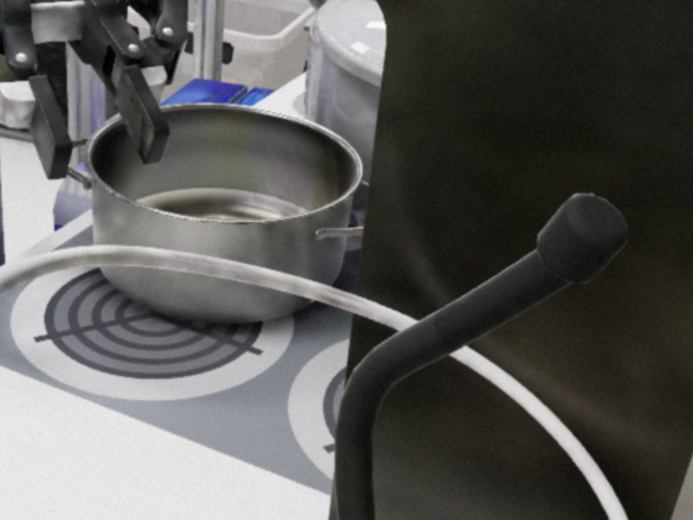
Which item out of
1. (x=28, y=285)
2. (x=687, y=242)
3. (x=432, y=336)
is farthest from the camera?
(x=28, y=285)

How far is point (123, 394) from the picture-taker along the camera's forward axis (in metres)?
0.405

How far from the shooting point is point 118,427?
389 mm

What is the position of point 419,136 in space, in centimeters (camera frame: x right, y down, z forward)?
(1.8, -3.0, 26.2)

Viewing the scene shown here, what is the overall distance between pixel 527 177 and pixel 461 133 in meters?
0.019

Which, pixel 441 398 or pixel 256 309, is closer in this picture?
pixel 441 398

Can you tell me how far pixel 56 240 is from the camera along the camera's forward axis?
0.499 metres

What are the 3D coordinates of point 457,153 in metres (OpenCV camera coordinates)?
(0.027, -0.026, 0.260)

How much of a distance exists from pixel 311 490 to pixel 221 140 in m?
0.211

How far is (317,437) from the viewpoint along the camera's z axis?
1.298 feet

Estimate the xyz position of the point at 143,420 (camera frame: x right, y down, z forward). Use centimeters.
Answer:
(-7.4, 5.9, 39.3)

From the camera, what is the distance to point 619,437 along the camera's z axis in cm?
27.6

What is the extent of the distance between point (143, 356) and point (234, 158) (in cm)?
13.7

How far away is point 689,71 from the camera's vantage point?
23.0 centimetres

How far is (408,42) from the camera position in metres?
0.253

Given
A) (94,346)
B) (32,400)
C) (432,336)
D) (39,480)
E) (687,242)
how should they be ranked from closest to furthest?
1. (432,336)
2. (687,242)
3. (39,480)
4. (32,400)
5. (94,346)

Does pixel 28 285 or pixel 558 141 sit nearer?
pixel 558 141

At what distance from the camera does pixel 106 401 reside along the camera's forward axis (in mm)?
400

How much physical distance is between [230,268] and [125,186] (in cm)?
27.3

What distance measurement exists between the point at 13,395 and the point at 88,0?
168 millimetres

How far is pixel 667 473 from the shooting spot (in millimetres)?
275

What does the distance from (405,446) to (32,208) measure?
1.677 meters

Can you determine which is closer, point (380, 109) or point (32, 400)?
point (380, 109)
